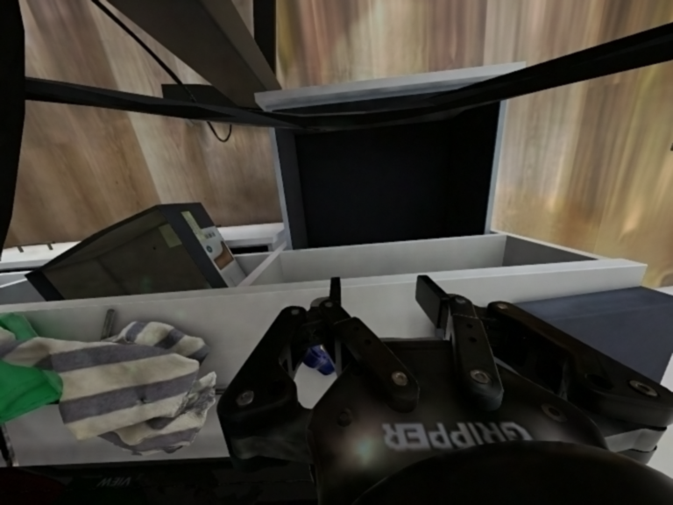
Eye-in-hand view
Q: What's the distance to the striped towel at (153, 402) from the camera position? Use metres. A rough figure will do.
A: 0.23 metres
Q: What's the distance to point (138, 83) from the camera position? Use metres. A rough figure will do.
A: 0.71 metres
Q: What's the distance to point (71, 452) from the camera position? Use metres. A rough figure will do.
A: 0.37 metres
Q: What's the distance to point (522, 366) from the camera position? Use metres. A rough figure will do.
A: 0.10 metres
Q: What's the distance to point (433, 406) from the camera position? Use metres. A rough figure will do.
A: 0.06 metres
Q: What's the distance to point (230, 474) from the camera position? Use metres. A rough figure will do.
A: 0.29 metres
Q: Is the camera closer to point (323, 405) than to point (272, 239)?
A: yes
